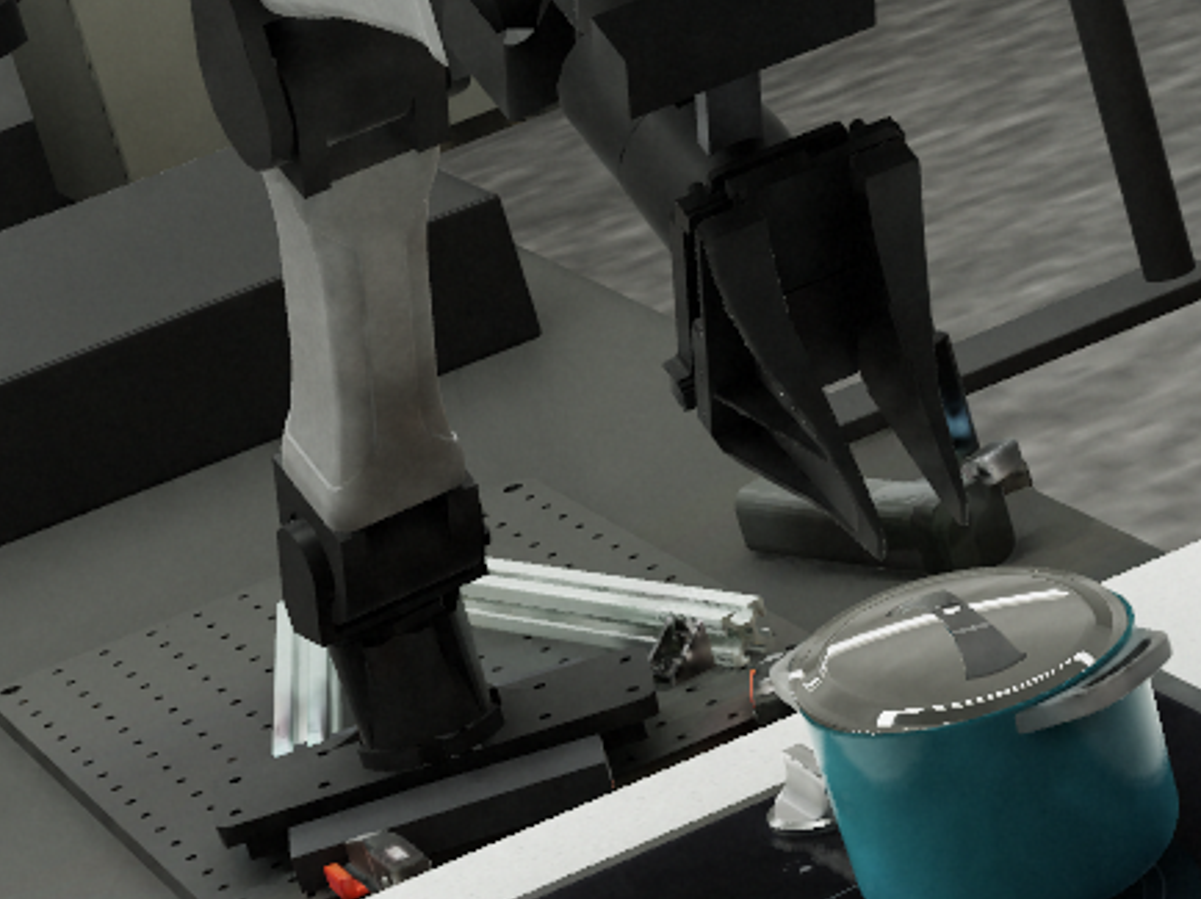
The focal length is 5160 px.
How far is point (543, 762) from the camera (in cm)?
222.7
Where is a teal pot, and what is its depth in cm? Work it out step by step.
Location: (947, 839)
Edge pixels: (830, 799), (1164, 742)
Size in the image = sqrt((1164 - 830)^2 + (799 - 742)^2) = 339 px
Physical size: about 11.0 cm
Depth = focal length * physical size / size in the image = 5160 * 11.0 / 339 = 167.4 cm
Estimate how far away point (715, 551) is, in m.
2.532
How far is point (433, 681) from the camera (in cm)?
223.0
